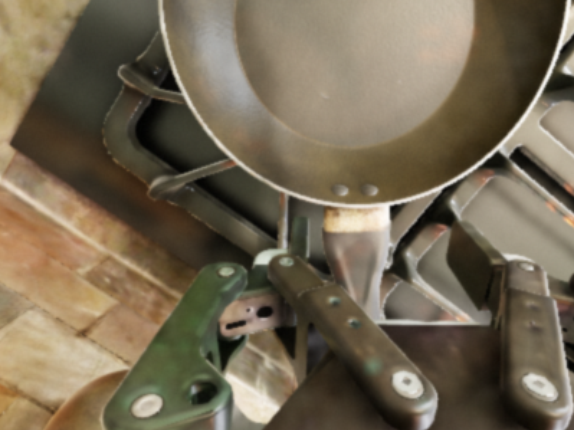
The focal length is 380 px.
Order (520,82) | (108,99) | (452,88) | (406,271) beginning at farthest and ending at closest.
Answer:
(108,99) > (406,271) > (452,88) > (520,82)

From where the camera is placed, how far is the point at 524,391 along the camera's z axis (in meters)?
0.07

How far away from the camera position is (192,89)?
0.658ft

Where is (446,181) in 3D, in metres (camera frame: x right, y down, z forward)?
(0.087, -0.018, 0.200)

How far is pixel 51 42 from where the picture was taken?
29.1 centimetres

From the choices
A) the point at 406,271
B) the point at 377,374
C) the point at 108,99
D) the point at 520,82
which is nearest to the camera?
the point at 377,374

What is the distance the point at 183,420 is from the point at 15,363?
19.0 centimetres

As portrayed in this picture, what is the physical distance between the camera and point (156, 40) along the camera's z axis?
0.26 metres

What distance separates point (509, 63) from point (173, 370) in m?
0.23

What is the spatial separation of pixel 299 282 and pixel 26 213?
29.0cm

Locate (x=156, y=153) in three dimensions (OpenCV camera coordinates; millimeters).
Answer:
(-103, -49, 302)

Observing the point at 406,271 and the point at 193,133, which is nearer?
the point at 406,271

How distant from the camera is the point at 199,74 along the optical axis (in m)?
0.21

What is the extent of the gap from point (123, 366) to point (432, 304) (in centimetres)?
24.4

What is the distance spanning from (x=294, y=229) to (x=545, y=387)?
97mm

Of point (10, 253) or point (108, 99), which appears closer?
point (10, 253)

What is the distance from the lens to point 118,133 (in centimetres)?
27.4

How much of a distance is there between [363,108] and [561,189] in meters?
0.19

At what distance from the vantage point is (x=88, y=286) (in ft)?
0.94

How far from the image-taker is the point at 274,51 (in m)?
0.22

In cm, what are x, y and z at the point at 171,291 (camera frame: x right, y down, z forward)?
(-10.1, 6.7, 33.8)

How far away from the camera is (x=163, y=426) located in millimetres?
69
